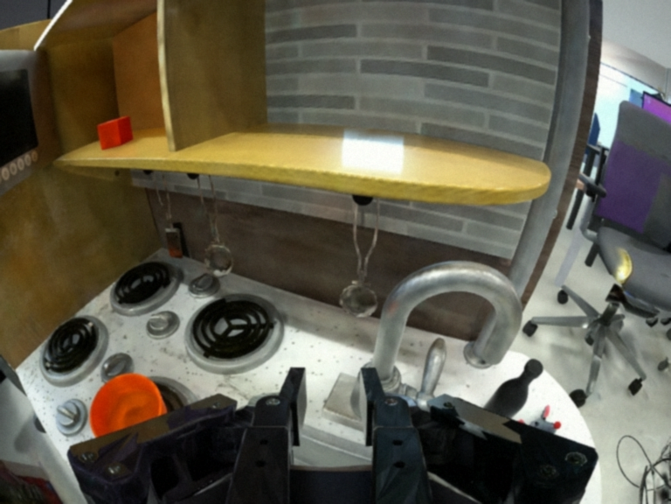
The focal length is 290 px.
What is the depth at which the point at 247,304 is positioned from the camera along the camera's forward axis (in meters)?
0.381

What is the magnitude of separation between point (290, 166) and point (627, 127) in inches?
56.32

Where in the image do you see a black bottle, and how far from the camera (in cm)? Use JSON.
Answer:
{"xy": [506, 394], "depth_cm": 20.3}

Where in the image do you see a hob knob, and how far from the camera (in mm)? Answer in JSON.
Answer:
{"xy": [113, 363], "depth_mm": 271}

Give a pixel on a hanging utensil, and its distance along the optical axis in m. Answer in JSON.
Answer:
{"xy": [361, 302], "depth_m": 0.307}

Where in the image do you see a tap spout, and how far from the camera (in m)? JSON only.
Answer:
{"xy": [500, 293], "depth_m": 0.152}

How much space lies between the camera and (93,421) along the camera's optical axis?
181 mm

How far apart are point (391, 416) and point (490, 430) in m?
0.031

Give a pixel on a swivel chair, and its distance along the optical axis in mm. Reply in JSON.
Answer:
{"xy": [638, 263], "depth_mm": 541}

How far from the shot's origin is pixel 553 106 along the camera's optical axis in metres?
0.168

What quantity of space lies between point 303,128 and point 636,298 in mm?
1216

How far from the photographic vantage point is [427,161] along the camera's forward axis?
151mm

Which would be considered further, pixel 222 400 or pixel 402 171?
pixel 402 171

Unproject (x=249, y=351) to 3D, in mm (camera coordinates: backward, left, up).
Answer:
(-319, 101, -116)

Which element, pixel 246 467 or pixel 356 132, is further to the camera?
pixel 356 132

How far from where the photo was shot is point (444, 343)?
0.248 meters

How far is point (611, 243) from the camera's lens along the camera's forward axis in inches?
25.73

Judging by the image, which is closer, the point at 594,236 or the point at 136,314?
the point at 136,314

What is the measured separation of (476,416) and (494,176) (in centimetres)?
12.0

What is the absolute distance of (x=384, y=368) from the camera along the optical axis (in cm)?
21.2

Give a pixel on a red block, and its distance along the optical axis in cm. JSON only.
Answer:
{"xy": [106, 130], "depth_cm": 22.5}

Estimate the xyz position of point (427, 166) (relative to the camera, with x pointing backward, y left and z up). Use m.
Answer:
(-0.142, -0.048, 0.044)

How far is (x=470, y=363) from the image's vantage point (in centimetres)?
31.3
